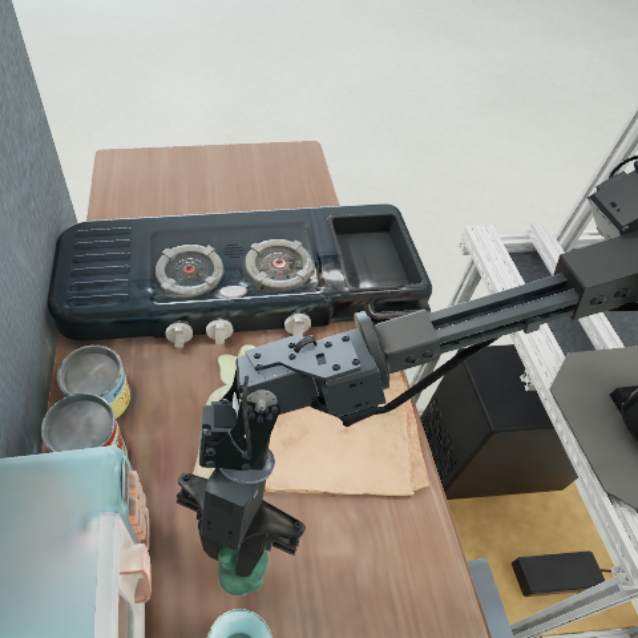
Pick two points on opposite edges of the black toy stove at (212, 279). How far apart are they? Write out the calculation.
Real span ≈ 46.5 cm
Opposite edges: (49, 289), (423, 267)
Span in pixels = √((423 − 49)² + (289 − 267)²) = 375 px
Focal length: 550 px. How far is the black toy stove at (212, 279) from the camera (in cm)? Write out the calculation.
Distance from the camera = focal length × real span / span in pixels = 550 × 46.5 / 375 = 68.2 cm
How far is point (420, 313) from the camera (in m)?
0.34
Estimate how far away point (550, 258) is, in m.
0.75
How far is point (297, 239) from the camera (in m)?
0.72
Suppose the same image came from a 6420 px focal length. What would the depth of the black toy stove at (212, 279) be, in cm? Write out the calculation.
Distance from the camera = focal length × real span / span in pixels = 6420 × 46.5 / 375 = 796.1 cm
